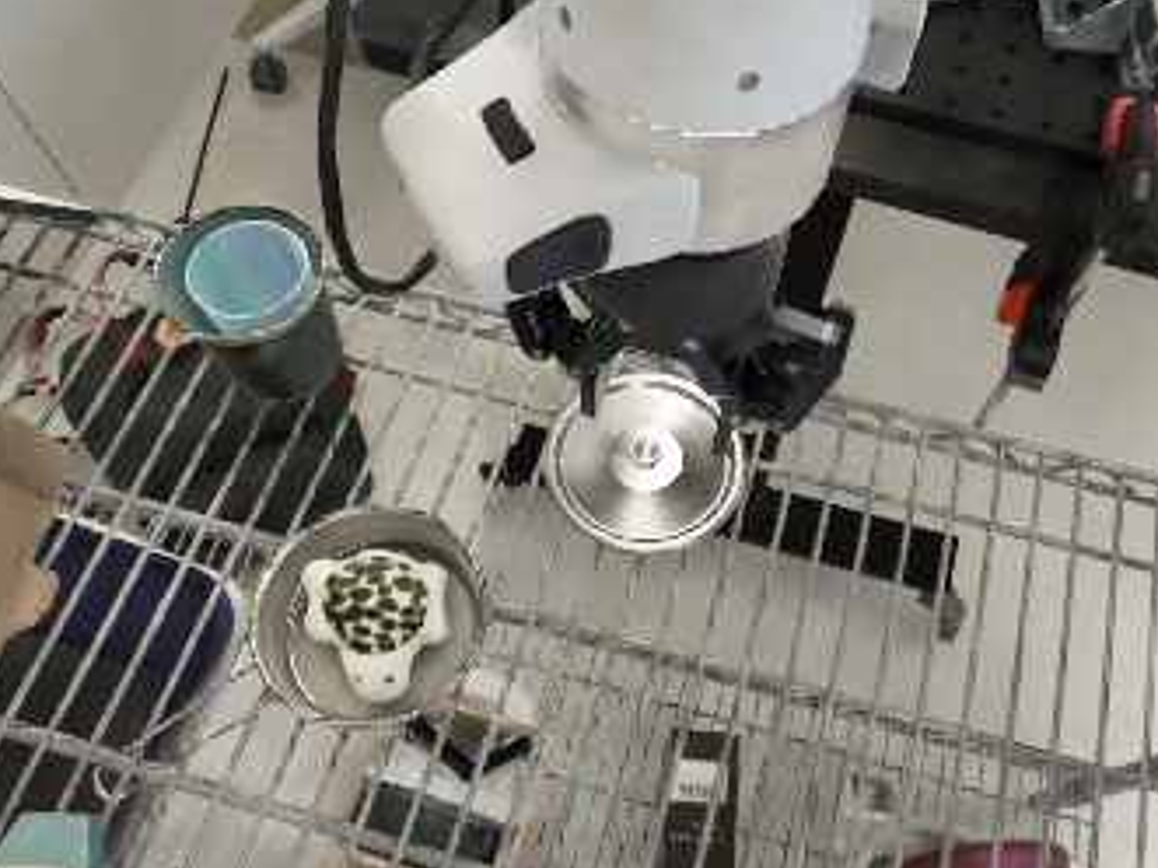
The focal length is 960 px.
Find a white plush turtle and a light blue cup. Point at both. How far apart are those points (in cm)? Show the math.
White plush turtle: pixel (397, 610), depth ≈ 40.7 cm
Light blue cup: pixel (239, 278), depth ≈ 45.6 cm
Gap across the image ≈ 17.6 cm
Depth gap = 45.6 - 40.7 = 4.9 cm
Distance = √(gap across the image² + depth gap²) = √(17.6² + 4.9²) = 18.3 cm
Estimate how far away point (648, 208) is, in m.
0.254
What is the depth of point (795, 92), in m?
0.234
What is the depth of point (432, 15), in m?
0.541
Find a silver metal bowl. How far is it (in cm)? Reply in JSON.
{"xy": [274, 607], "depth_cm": 41.8}
